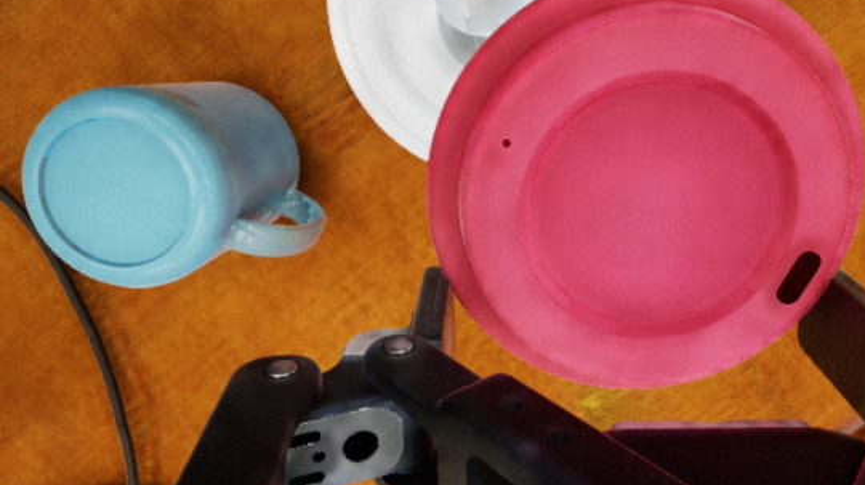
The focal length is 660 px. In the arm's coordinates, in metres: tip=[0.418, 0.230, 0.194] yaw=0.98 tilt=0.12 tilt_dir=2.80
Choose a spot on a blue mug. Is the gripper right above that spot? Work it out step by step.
Blue mug: at (125, 178)
Going straight down, the gripper lands at: (571, 182)
Gap right in the picture ≈ -0.174 m
Gap up in the picture ≈ 0.015 m
Picture right, in the arm's axes = (cos(yaw), sin(yaw)) = (cos(0.98), sin(0.98)) = (0.557, 0.830)
Picture up, in the arm's axes = (-sin(yaw), cos(yaw)) = (-0.830, 0.557)
Move = gap right × picture right + gap up × picture up = -0.174 × (0.557, 0.830) + 0.015 × (-0.830, 0.557) = (-0.109, -0.136) m
New position = tip + move = (0.418, 0.230) + (-0.109, -0.136) = (0.309, 0.094) m
Length of the move = √((-0.109)² + (-0.136)²) = 0.174 m
Lined up (within 0.02 m)? 0.174 ≥ 0.02, so no
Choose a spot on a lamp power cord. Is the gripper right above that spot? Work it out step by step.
Lamp power cord: at (120, 407)
Going straight down, the gripper lands at: (571, 182)
Gap right in the picture ≈ -0.239 m
Gap up in the picture ≈ -0.122 m
Picture right, in the arm's axes = (cos(yaw), sin(yaw)) = (cos(0.98), sin(0.98)) = (0.557, 0.830)
Picture up, in the arm's axes = (-sin(yaw), cos(yaw)) = (-0.830, 0.557)
Move = gap right × picture right + gap up × picture up = -0.239 × (0.557, 0.830) + (-0.122) × (-0.830, 0.557) = (-0.032, -0.266) m
New position = tip + move = (0.418, 0.230) + (-0.032, -0.266) = (0.386, -0.036) m
Length of the move = √((-0.032)² + (-0.266)²) = 0.268 m
Lined up (within 0.02 m)? 0.268 ≥ 0.02, so no
